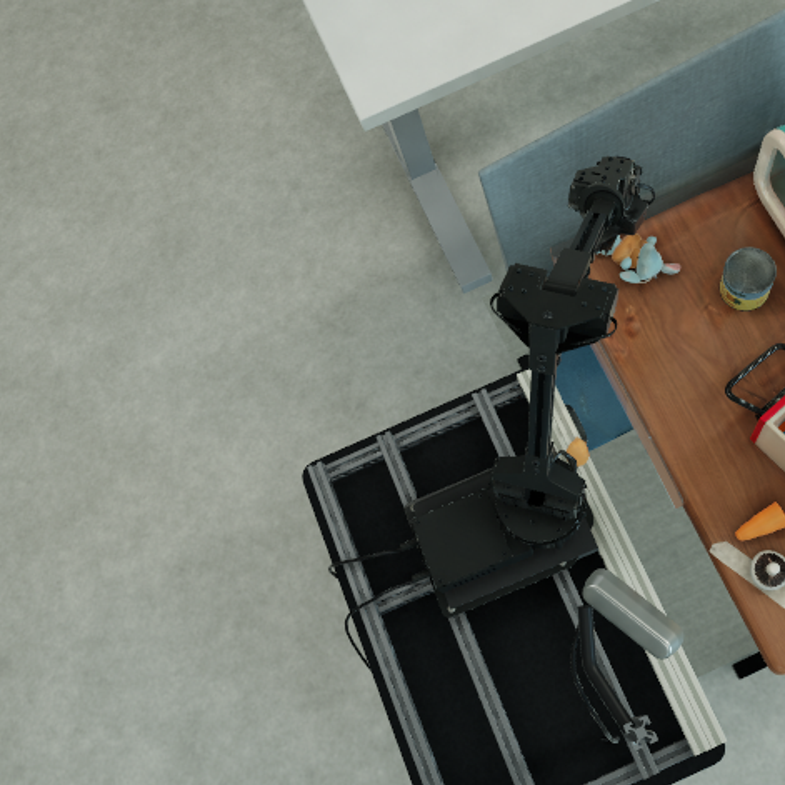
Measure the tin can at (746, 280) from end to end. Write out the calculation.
Real size ≈ 8.2 cm
Opposite edges: (736, 309), (758, 248)
Size in the image = √((758 - 736)² + (309 - 248)²) = 65 px
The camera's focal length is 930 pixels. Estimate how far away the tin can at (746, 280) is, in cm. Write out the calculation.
Distance from the camera = focal length · real size / size in the image = 930 · 8.2 / 65 = 117.3 cm
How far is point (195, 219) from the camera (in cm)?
213.0
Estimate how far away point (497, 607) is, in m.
1.139
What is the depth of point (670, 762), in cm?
104.4
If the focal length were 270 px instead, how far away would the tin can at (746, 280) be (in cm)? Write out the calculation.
Distance from the camera = focal length · real size / size in the image = 270 · 8.2 / 65 = 34.1 cm
